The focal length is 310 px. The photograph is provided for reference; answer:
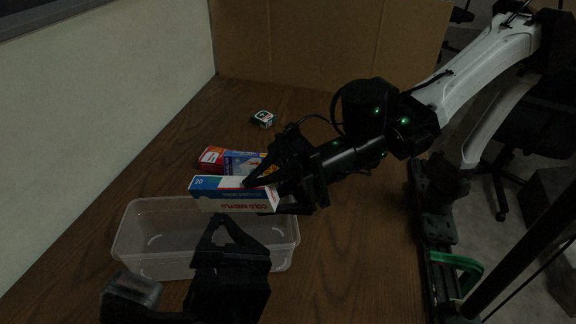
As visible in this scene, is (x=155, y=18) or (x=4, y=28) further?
(x=155, y=18)

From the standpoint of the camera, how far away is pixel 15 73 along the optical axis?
1.614 feet

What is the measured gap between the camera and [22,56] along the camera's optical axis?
19.59 inches

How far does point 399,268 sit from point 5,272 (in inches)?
28.54

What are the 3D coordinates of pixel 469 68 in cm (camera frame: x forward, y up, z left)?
(42.6, 13.1, -25.5)

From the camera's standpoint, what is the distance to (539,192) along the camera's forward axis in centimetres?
163.8

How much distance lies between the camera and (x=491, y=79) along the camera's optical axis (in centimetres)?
44.7

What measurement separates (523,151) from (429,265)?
1.24 meters

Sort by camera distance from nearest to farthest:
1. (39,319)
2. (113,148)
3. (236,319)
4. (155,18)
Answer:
(236,319)
(39,319)
(113,148)
(155,18)

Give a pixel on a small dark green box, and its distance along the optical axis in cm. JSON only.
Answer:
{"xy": [267, 119], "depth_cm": 96.6}

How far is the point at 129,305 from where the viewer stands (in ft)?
0.75

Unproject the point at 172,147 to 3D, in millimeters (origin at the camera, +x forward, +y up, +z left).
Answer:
(876, 42, 333)

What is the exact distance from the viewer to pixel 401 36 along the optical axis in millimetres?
1008

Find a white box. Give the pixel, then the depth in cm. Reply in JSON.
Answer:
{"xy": [230, 192], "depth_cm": 41.3}

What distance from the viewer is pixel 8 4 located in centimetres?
49.4

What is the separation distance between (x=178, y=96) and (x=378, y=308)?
0.84 m

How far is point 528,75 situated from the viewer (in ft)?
1.55

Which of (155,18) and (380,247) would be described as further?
(155,18)

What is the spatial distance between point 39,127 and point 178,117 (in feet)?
1.52
